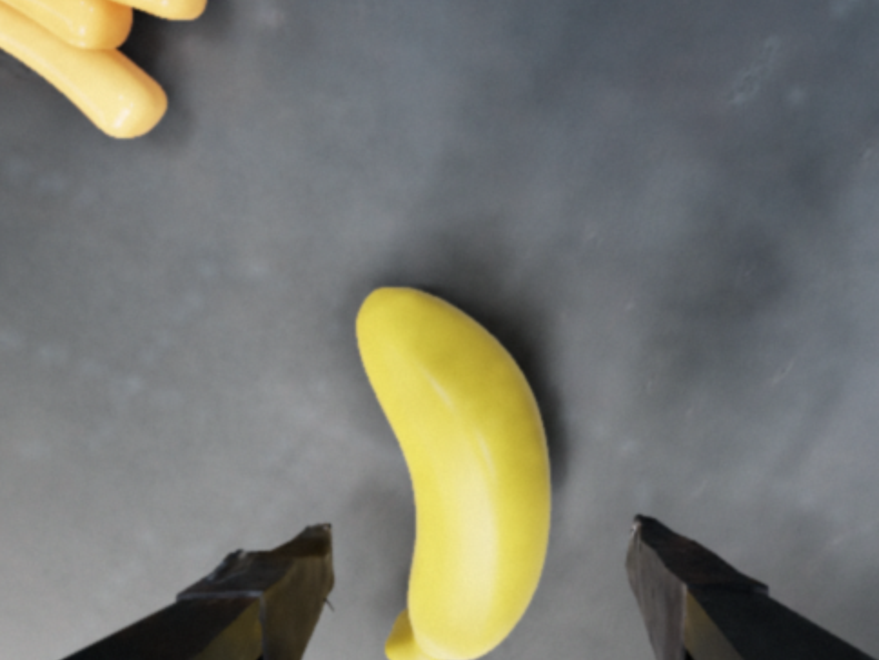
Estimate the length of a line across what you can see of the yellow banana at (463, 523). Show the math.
Real size ≈ 7.4 cm
Edge pixels: (444, 300), (476, 658)
Size in the image = sqrt((476 - 444)^2 + (658 - 300)^2) = 359 px
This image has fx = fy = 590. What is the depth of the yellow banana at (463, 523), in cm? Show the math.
Depth = focal length * real size / size in the image = 590 * 7.4 / 359 = 12.2 cm
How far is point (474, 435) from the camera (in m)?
0.107
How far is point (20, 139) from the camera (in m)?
0.122
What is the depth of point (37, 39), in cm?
10.4
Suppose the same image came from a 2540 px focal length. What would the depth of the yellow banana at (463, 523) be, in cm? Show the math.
Depth = focal length * real size / size in the image = 2540 * 7.4 / 359 = 52.4 cm
